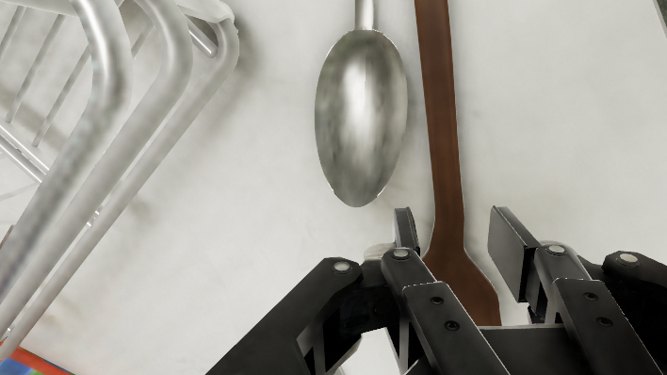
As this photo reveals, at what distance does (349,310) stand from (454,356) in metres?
0.04

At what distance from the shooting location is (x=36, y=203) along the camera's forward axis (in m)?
0.12

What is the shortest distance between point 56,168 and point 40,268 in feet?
0.35

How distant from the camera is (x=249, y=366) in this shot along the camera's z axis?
0.272 feet

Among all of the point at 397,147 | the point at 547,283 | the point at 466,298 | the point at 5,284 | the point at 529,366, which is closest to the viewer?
the point at 529,366

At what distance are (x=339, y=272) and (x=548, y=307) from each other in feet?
0.19

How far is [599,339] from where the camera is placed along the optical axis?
0.246 feet

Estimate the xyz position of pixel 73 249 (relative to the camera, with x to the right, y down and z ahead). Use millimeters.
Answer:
(-161, 39, 269)

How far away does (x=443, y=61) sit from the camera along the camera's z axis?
7.40 inches

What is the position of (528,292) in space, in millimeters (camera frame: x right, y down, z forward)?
(65, 35, 126)

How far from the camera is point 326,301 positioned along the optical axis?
0.337 feet

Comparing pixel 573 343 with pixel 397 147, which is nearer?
pixel 573 343

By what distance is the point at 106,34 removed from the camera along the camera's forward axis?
9.7cm

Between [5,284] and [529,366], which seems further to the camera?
[5,284]

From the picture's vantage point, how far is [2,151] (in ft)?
0.83

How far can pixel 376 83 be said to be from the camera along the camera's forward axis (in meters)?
0.21

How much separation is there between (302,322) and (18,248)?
0.311ft
